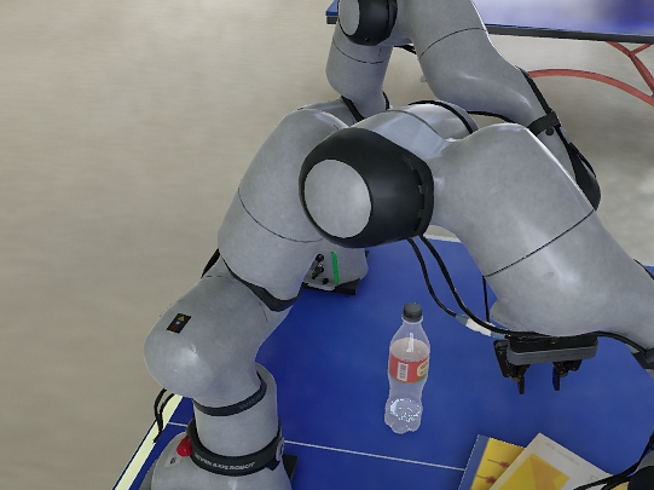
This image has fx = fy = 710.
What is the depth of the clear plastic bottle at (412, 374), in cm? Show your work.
Real size ≈ 6.4 cm
Opposite edges: (388, 372), (427, 376)
Apparent size = sqrt((427 - 388)^2 + (376 - 372)^2) = 39 px
Depth = focal length * real size / apparent size = 710 * 6.4 / 39 = 116.5 cm
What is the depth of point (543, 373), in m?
1.347
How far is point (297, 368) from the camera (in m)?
1.325
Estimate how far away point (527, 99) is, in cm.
102.5
